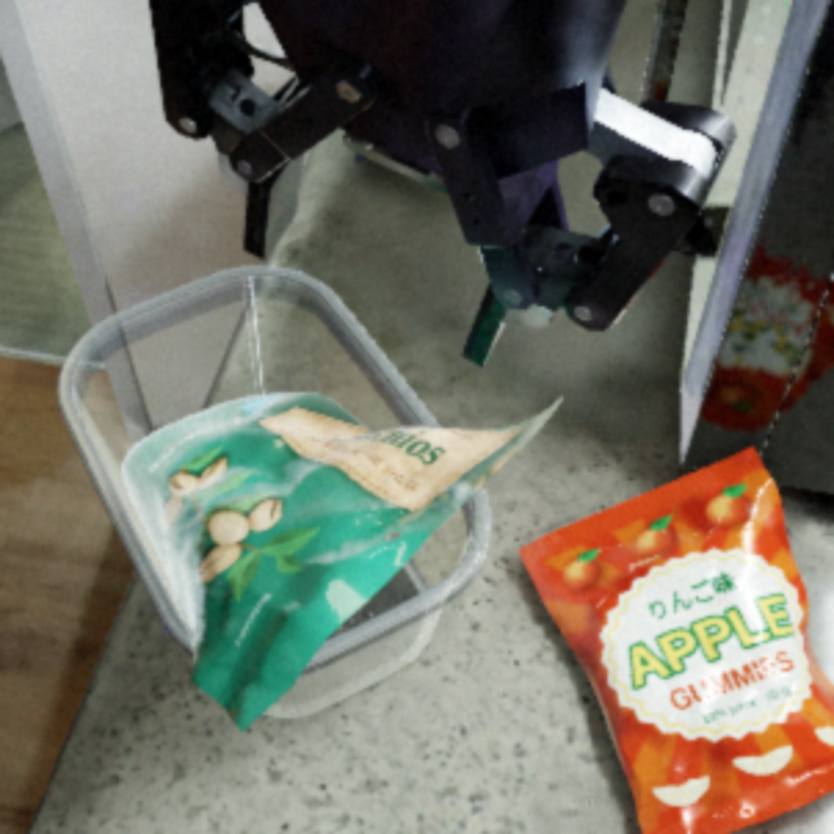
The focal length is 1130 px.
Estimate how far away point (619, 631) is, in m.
0.444
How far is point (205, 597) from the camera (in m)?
0.388
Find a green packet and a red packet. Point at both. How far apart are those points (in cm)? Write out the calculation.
Green packet: at (299, 484), depth: about 40.9 cm
Red packet: at (727, 730), depth: about 41.4 cm
Gap in the image plane: about 18.1 cm
Depth gap = 41.4 - 40.9 = 0.5 cm
Straight-line distance = sqrt(gap in the image plane^2 + depth gap^2) = sqrt(18.1^2 + 0.5^2) = 18.1 cm
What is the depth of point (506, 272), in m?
0.290
